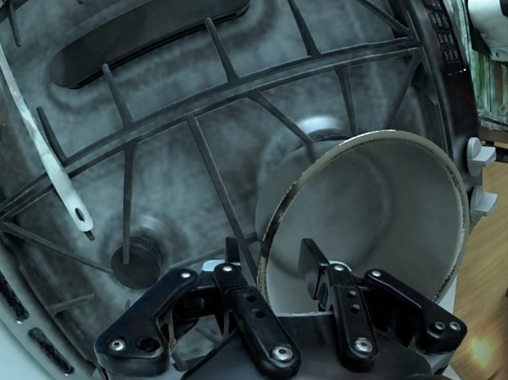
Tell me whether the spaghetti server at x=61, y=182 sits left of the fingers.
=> Yes
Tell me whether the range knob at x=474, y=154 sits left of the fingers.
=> No
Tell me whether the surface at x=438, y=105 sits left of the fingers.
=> No
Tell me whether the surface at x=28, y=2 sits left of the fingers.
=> Yes
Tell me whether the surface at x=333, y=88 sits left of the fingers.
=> No
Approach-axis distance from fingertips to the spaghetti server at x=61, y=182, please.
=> 7.5 centimeters from the fingertips.
